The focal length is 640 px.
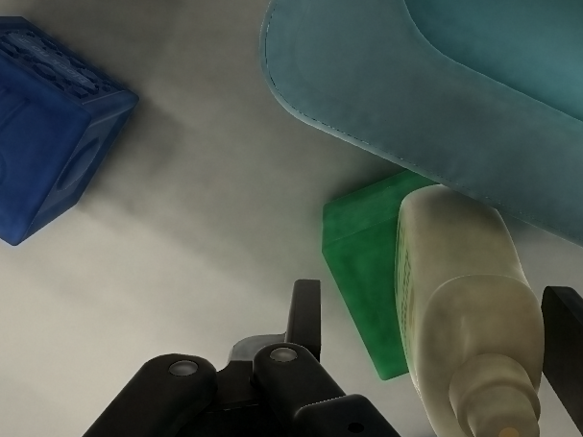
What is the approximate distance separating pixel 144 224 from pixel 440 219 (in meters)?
0.14

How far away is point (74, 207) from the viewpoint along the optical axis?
26.4 cm

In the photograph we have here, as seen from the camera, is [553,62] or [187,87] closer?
[553,62]

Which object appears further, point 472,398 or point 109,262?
point 109,262

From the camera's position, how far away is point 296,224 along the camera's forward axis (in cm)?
26.1

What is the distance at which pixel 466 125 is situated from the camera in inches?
5.81

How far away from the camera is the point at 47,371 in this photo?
11.37 inches

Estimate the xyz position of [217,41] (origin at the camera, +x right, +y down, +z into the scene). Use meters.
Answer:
(-0.028, -0.066, 0.241)

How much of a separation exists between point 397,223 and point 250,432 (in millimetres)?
103

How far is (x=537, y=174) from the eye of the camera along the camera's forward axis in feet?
0.49

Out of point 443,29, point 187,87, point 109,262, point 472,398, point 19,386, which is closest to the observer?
point 472,398

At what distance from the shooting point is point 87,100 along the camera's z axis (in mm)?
211

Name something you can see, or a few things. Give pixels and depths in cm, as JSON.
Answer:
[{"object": "blue block", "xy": [37, 116], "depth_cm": 20.1}]

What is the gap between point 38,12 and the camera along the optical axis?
0.24m

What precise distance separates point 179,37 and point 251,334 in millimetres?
126

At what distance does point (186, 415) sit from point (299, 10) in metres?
0.09

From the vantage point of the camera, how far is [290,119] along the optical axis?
24.8cm

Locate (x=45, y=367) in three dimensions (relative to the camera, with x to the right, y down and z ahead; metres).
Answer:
(-0.111, 0.067, 0.288)
